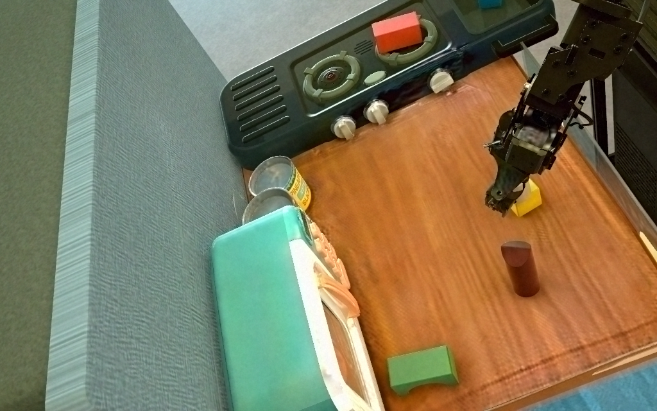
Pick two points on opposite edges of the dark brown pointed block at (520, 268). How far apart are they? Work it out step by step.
Actual span ≈ 2.7 cm
Opposite edges: (507, 272), (535, 265)
Apparent span = √((535 - 507)² + (272 - 265)²) = 29 px
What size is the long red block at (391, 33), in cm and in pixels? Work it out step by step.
Actual span ≈ 6.0 cm
Opposite edges: (375, 38), (420, 26)
Apparent span = √((420 - 375)² + (38 - 26)²) = 47 px
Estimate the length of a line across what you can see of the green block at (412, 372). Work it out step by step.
Actual span ≈ 6.4 cm
Opposite edges: (389, 378), (454, 364)
Apparent span = √((454 - 389)² + (378 - 364)²) = 66 px
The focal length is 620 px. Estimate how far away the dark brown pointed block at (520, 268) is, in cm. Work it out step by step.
Distance = focal length · actual span / apparent span = 620 · 2.7 / 29 = 57.7 cm
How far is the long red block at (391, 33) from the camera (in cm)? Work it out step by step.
Distance = focal length · actual span / apparent span = 620 · 6.0 / 47 = 79.1 cm
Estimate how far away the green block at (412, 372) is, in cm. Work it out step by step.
Distance = focal length · actual span / apparent span = 620 · 6.4 / 66 = 60.1 cm
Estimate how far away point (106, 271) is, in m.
0.44
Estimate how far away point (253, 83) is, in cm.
92.4
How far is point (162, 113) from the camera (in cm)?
68.9
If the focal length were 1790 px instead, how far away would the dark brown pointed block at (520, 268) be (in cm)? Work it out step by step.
Distance = focal length · actual span / apparent span = 1790 · 2.7 / 29 = 166.7 cm
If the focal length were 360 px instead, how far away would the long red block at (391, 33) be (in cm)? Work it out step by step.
Distance = focal length · actual span / apparent span = 360 · 6.0 / 47 = 46.0 cm
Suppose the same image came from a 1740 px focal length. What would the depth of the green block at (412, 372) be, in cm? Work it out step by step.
Distance = focal length · actual span / apparent span = 1740 · 6.4 / 66 = 168.7 cm
